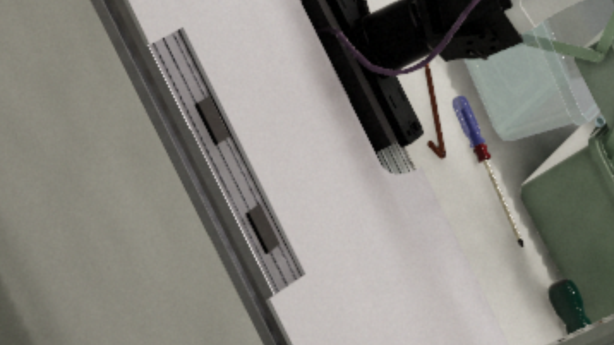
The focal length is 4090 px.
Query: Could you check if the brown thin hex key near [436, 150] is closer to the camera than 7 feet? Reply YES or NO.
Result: NO.
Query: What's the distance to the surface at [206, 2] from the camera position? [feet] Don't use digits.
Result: Twelve feet.
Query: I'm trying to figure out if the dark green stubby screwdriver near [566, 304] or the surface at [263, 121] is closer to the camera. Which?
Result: The surface at [263, 121].
